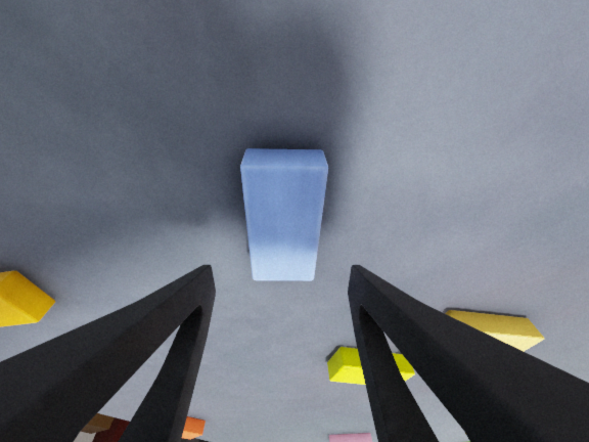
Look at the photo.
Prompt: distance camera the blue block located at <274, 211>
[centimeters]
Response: 9.4 centimeters

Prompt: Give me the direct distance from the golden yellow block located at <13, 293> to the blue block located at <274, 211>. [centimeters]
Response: 15.4 centimeters

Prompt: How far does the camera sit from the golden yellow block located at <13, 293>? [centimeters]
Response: 12.8 centimeters

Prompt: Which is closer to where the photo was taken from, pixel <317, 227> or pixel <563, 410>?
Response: pixel <563, 410>

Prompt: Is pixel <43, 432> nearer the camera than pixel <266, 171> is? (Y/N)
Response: Y

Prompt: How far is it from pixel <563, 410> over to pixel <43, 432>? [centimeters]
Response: 6.3 centimeters

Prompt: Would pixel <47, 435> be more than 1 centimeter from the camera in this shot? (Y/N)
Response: Y

